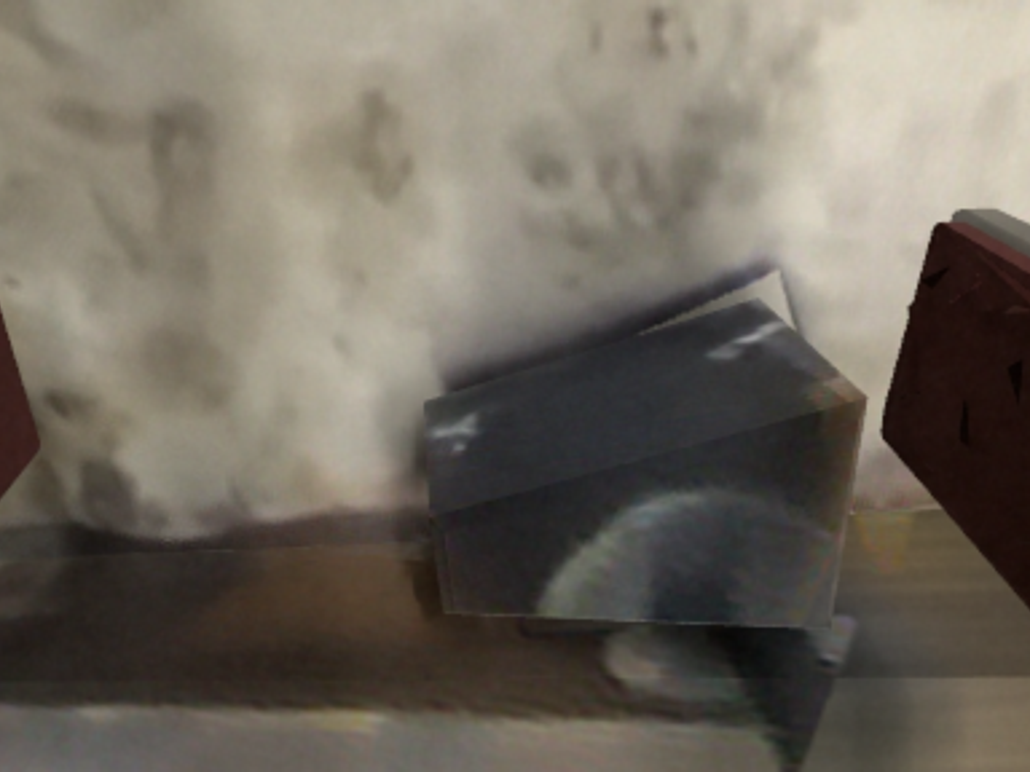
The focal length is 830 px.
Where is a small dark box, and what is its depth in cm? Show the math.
Location: (730, 524)
Edges: (426, 449), (855, 466)
Size in pixels = √((855 − 426)² + (466 − 449)²) = 429 px
Actual size ≈ 5.2 cm
Depth = focal length × actual size / size in pixels = 830 × 5.2 / 429 = 10.1 cm
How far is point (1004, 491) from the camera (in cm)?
6.1
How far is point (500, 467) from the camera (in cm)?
10.2
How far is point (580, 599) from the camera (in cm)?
10.2
